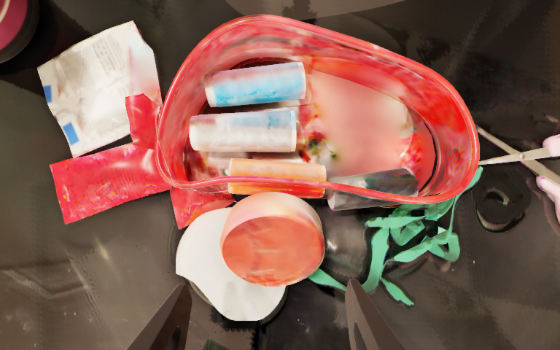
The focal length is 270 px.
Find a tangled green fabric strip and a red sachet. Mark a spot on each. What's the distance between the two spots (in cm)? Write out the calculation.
Tangled green fabric strip: at (406, 223), depth ≈ 15.9 cm
Red sachet: at (119, 179), depth ≈ 16.4 cm
Gap in the image plane ≈ 17.3 cm
Depth gap = 16.4 - 15.9 = 0.5 cm
Straight-line distance = √(gap in the image plane² + depth gap²) = √(17.3² + 0.5²) = 17.3 cm
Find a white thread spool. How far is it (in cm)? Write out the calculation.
Location: (275, 134)
Opposite edges: (189, 131), (295, 131)
Size in the image = 295 - 189 = 106 px
Actual size ≈ 5.5 cm
Depth = focal length · actual size / size in the image = 270 · 5.5 / 106 = 14.0 cm
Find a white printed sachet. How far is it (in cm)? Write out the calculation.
Location: (90, 106)
Opposite edges: (51, 112), (155, 63)
Size in the image = √((155 - 51)² + (112 - 63)²) = 115 px
Actual size ≈ 7.1 cm
Depth = focal length · actual size / size in the image = 270 · 7.1 / 115 = 16.7 cm
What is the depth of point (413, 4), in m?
0.179
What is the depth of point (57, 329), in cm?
16.3
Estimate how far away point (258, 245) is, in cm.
12.8
